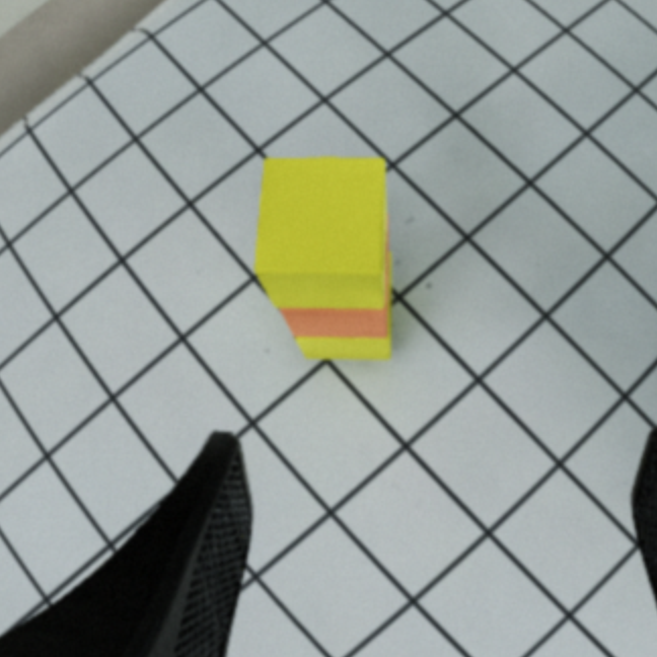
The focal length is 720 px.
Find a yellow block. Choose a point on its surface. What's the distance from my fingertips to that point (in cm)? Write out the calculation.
Where the fingertips would meet: at (445, 468), depth ≈ 13.4 cm
Yellow block: at (335, 224), depth ≈ 19.5 cm
Ahead = object depth - fingertip depth = 19.5 - 13.4 = 6.1 cm
Right of the fingertips ≈ -2.6 cm
Down from the fingertips ≈ -5.1 cm
Distance = √(ahead² + right² + down²) = √(6.1² + (-2.6)² + (-5.1)²) = 8.4 cm
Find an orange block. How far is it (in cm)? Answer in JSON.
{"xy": [303, 325], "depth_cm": 23.8}
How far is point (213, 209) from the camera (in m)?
0.30
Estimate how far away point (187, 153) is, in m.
0.31
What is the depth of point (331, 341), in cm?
25.6
